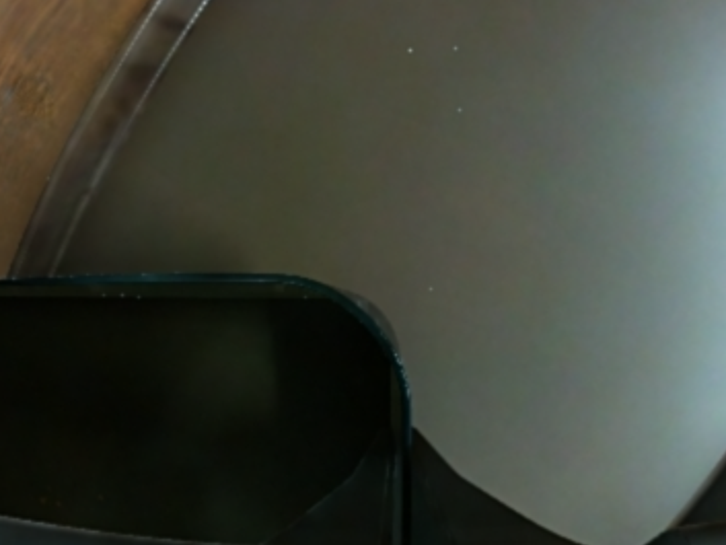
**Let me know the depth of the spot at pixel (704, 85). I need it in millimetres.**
Estimated at 183mm.

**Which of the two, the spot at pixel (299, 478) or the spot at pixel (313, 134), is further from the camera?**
The more distant is the spot at pixel (313, 134).

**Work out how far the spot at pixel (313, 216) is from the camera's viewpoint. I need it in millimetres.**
About 208mm.

